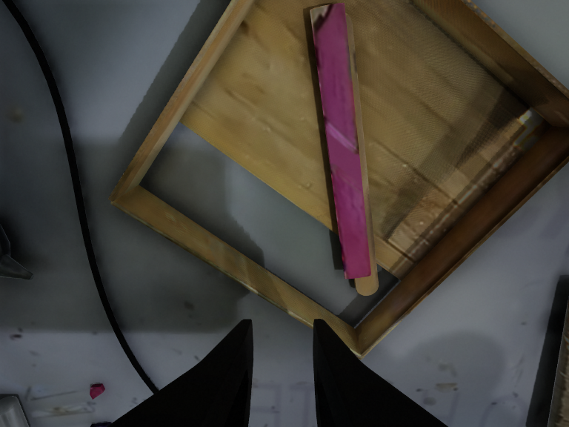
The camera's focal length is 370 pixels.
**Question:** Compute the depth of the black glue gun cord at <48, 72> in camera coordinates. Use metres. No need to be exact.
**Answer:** 0.12 m

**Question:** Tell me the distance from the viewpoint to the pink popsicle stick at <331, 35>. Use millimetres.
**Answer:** 111 mm

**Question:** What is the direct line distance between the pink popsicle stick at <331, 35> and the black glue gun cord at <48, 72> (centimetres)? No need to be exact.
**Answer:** 9 cm

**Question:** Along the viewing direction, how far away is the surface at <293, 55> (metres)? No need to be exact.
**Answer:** 0.12 m

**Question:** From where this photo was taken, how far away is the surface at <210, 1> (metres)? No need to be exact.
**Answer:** 0.11 m

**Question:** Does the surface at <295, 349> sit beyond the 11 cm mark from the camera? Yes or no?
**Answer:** yes

